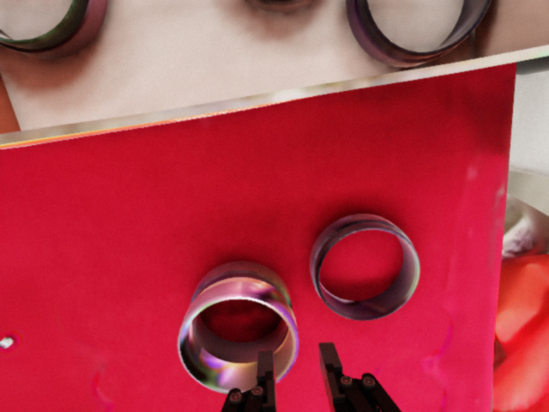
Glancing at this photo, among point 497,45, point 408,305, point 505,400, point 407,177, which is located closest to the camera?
point 497,45

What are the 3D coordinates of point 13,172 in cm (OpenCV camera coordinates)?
(-16.9, -2.2, 19.4)

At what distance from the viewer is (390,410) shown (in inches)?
4.81

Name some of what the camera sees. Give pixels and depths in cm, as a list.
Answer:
- loose metal collar [192, 356]: 19.0 cm

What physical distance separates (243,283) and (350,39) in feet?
0.52

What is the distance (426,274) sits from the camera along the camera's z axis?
0.739 feet

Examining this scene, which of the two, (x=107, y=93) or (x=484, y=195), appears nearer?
(x=107, y=93)

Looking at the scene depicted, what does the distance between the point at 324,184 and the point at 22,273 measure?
0.22 m

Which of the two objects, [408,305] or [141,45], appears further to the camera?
[408,305]

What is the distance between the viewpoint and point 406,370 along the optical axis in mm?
249

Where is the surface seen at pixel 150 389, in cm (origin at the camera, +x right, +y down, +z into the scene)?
(-10.1, 14.9, 24.4)

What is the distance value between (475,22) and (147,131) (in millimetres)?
195

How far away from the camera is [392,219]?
0.21m

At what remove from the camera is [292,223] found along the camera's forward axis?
211 millimetres

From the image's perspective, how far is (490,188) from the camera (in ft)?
0.69

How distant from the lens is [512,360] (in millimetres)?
477

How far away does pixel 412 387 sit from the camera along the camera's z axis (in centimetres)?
25.4

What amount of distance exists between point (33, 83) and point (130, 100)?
0.06 metres
